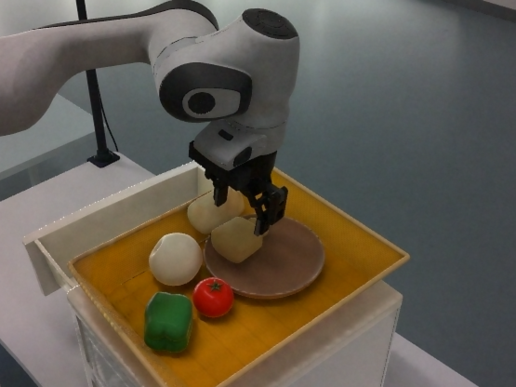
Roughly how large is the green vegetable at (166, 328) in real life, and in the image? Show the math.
Actual span ~ 8.0 cm
Opposite edges: (165, 350), (170, 293)
Span in pixels = sqrt((170 - 165)**2 + (350 - 293)**2) = 57 px
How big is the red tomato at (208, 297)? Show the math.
Actual span ~ 6.0 cm
Opposite edges: (192, 297), (233, 297)
Span in pixels = 233 - 192 = 41 px
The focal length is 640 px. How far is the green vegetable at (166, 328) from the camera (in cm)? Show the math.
Distance = focal length * actual span / span in pixels = 640 * 8.0 / 57 = 89.8 cm
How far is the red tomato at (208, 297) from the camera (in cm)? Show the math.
Distance = focal length * actual span / span in pixels = 640 * 6.0 / 41 = 93.7 cm
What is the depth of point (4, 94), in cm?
69.6
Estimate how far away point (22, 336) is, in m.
1.35
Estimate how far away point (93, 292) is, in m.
0.95
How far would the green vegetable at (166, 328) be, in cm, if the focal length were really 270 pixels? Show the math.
Distance = focal length * actual span / span in pixels = 270 * 8.0 / 57 = 37.9 cm
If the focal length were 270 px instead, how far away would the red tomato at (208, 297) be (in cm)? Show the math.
Distance = focal length * actual span / span in pixels = 270 * 6.0 / 41 = 39.5 cm
